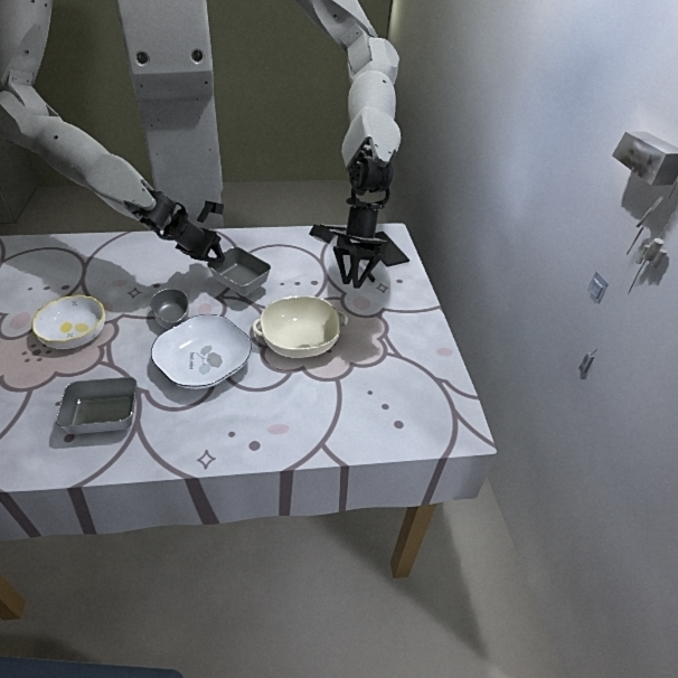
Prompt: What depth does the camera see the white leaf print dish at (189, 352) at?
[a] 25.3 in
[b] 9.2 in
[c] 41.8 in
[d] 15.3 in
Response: c

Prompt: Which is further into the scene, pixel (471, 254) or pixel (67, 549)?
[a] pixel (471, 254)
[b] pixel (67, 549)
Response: a

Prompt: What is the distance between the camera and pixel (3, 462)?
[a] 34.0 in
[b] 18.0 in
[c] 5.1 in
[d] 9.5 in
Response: a

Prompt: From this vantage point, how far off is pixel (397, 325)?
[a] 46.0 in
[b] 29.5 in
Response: a

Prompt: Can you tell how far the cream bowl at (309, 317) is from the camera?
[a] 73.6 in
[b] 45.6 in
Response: b

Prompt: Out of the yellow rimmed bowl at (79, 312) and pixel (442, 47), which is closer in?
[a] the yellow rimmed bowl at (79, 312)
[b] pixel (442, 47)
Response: a

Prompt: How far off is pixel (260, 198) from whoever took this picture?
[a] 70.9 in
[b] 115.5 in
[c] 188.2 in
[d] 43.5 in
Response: b

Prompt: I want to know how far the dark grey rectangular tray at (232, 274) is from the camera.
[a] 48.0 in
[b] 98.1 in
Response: a

